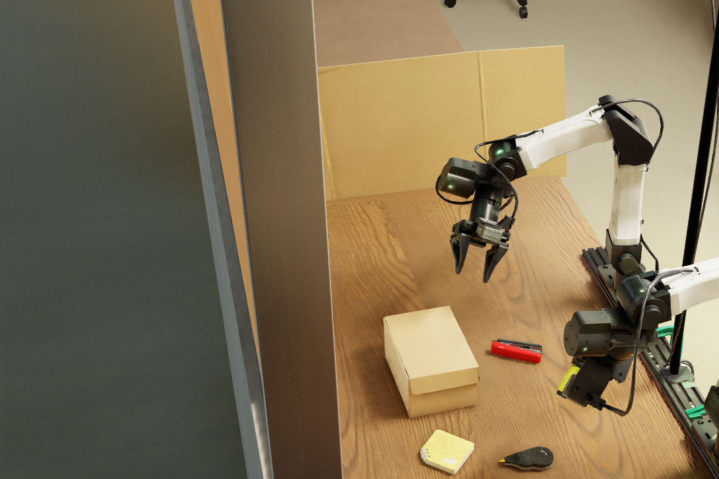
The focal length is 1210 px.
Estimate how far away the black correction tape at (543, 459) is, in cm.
220.6
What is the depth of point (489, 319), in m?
2.548
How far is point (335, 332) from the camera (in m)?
2.517
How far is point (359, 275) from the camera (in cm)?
268.4
